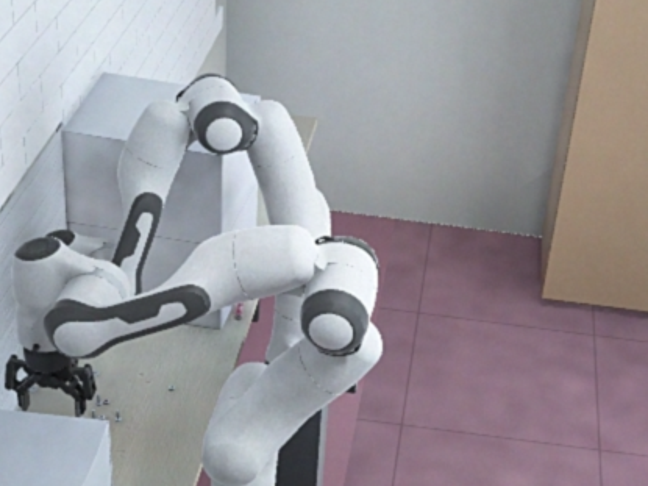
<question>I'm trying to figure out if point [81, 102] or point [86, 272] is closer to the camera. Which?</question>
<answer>Looking at point [81, 102] and point [86, 272], the camera sits closer to point [86, 272].</answer>
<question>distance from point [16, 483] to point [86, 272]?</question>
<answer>Measured point to point, point [16, 483] and point [86, 272] are 0.35 m apart.</answer>
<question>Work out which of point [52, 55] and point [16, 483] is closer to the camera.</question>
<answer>From the camera's viewpoint, the closer of point [52, 55] and point [16, 483] is point [16, 483].</answer>
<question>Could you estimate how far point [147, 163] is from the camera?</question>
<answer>Measured from the camera, point [147, 163] is 2.50 m away.</answer>
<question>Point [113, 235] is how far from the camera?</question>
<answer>From where the picture was taken, point [113, 235] is about 2.89 m away.</answer>
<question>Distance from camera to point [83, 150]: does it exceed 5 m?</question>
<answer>No.</answer>
